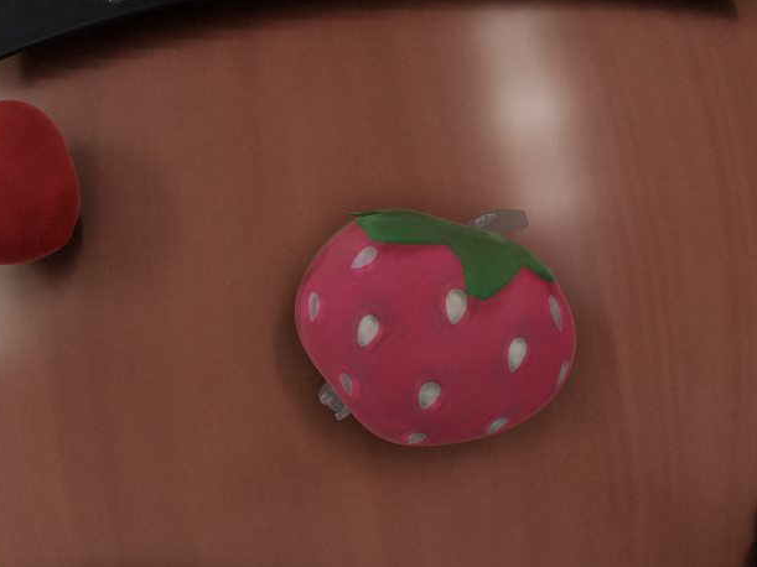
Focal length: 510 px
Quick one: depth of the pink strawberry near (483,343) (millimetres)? roughly 116 millimeters
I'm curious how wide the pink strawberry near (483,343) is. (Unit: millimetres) roughly 72 millimeters
